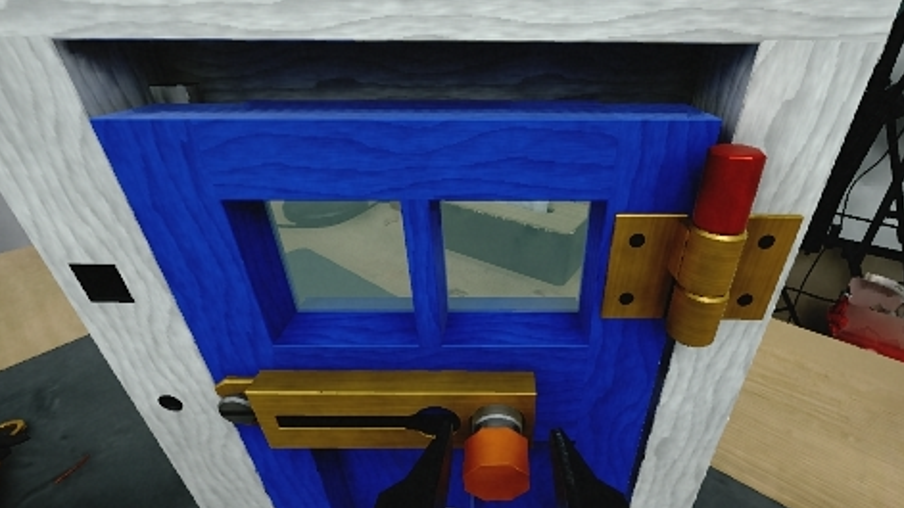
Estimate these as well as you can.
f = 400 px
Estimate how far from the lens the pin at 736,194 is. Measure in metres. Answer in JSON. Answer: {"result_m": 0.094}
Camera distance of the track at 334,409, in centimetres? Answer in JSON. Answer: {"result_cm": 13.5}
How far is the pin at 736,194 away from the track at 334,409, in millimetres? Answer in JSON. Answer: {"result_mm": 137}
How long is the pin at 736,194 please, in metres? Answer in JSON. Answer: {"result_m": 0.022}
